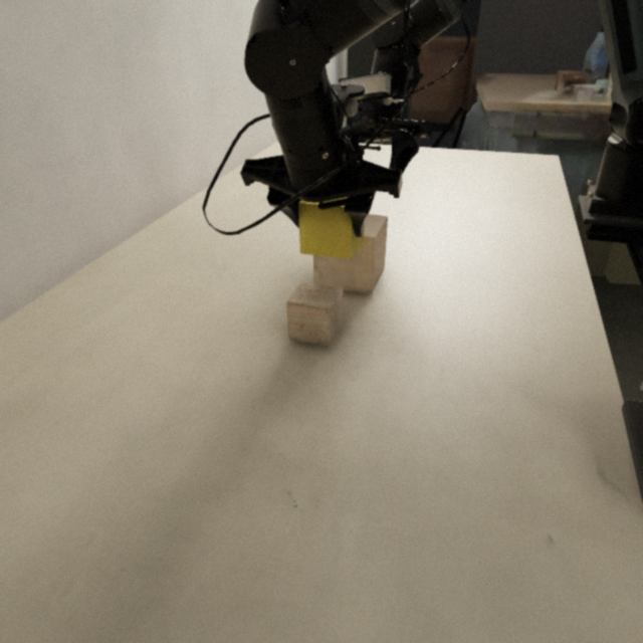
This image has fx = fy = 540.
In camera coordinates, the surface at (345, 216) has a depth of 57.9cm.
In camera coordinates, the surface at (630, 79) has a depth of 78.9cm.
In camera coordinates, the striped grain wooden cube at (324, 305) has a depth of 58.2cm.
In camera coordinates, the surface at (641, 528) has a depth of 39.9cm.
In camera coordinates, the surface at (127, 317) has a depth of 66.4cm.
In camera coordinates, the surface at (641, 47) has a depth of 76.9cm.
The vector from the surface at (136, 344) to the striped grain wooden cube at (324, 305) has a length of 21.9cm.
